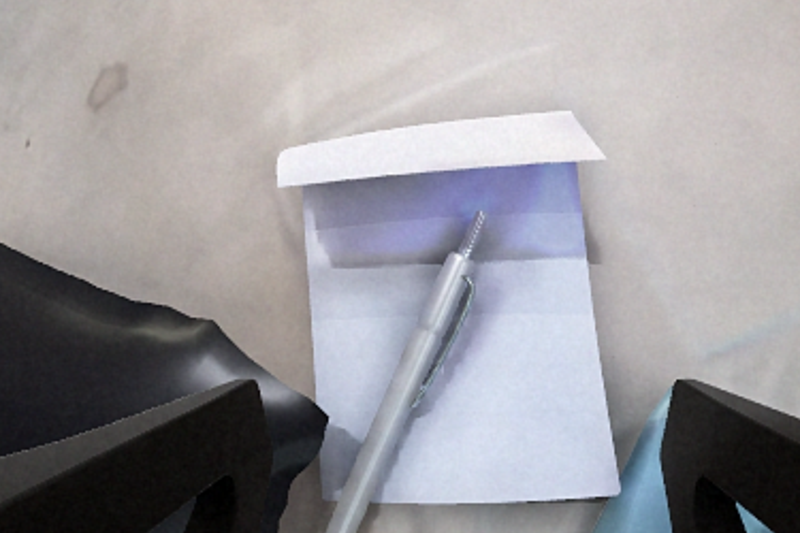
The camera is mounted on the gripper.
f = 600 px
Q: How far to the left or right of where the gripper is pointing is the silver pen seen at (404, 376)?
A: 1.9 cm left.
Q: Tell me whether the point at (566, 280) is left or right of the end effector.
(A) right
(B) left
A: A
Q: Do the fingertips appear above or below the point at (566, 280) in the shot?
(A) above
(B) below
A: B
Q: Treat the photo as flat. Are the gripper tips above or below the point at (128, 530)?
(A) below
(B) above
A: B
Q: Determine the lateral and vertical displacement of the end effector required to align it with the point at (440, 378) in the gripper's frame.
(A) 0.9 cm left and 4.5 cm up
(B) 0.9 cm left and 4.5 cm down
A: B
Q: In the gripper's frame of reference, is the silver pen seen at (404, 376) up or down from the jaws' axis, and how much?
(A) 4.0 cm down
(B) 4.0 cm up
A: A
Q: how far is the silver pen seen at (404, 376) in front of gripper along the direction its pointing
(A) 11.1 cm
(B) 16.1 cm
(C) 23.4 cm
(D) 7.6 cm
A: D
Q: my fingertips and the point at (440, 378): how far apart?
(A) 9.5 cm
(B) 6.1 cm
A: A
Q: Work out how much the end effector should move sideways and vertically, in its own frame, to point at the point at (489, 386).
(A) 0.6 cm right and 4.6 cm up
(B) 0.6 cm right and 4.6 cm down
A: B
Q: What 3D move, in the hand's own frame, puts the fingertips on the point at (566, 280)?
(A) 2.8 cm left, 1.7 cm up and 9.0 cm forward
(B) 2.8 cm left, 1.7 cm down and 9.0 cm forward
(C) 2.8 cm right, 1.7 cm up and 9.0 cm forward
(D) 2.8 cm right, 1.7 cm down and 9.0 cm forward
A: D
